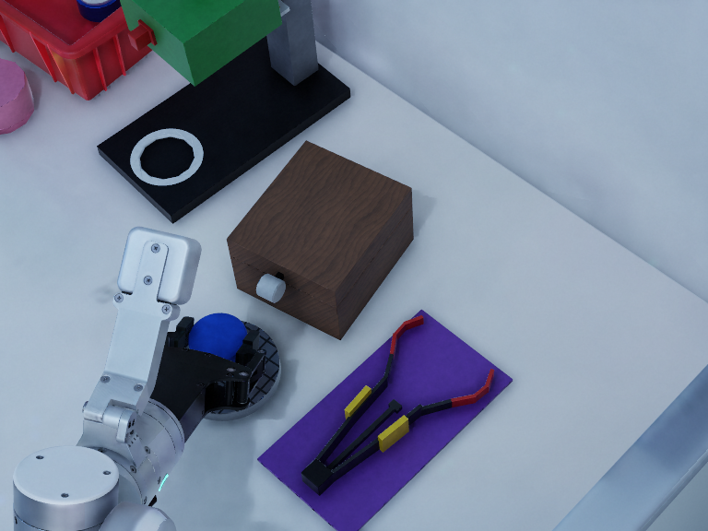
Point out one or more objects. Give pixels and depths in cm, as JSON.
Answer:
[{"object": "case", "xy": [308, 216], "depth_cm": 110.7}]

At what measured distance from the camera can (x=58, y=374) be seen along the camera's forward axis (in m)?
1.118

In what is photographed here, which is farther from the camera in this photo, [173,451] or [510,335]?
[510,335]

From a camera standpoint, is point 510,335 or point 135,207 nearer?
point 510,335

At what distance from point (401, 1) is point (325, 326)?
271 millimetres

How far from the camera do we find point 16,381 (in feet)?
3.665

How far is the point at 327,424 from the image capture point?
1.076 m

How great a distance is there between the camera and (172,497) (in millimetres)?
1053

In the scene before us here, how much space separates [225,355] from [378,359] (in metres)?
0.124

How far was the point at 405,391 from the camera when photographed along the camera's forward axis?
3.571 ft

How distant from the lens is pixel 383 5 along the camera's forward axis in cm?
118.5

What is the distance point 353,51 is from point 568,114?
0.821 feet

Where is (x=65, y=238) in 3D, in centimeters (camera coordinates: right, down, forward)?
(-23.8, -2.2, 119.4)

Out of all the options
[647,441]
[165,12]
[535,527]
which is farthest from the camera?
[165,12]

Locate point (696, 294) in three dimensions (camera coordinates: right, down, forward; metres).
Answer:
(0.267, 0.023, 1.127)

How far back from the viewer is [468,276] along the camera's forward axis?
115.0 centimetres

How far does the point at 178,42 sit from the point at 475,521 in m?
0.416

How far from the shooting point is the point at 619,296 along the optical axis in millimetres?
1131
